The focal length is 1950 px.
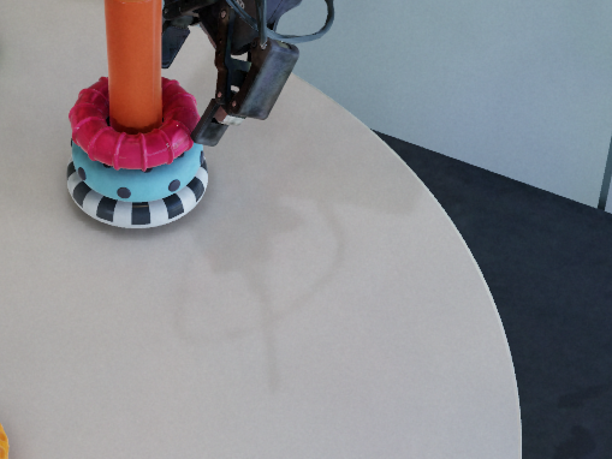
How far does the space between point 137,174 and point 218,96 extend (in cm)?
8.5

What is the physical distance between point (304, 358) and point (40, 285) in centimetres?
20.0

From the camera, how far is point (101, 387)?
52.63 inches

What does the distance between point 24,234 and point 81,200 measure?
0.160ft

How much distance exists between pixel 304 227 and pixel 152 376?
0.183m

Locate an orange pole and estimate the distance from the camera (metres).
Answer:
[126, 22], 1.340 metres

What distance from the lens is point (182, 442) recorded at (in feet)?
4.284

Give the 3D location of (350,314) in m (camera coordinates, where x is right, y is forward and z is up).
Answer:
(0.032, 1.395, -0.060)

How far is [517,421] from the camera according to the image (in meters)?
1.331

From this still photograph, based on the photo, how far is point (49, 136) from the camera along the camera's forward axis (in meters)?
1.514

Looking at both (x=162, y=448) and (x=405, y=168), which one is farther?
(x=405, y=168)

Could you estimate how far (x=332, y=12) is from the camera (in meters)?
1.313

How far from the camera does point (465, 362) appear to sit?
1.367m

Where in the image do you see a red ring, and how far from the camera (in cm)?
(129, 158), 139.3 cm

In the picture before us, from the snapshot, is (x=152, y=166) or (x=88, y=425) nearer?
(x=88, y=425)

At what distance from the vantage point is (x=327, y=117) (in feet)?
5.064

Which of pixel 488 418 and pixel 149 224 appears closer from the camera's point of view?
pixel 488 418

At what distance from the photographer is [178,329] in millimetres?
1377

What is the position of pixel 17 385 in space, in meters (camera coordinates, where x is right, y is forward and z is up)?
(-0.197, 1.335, -0.107)
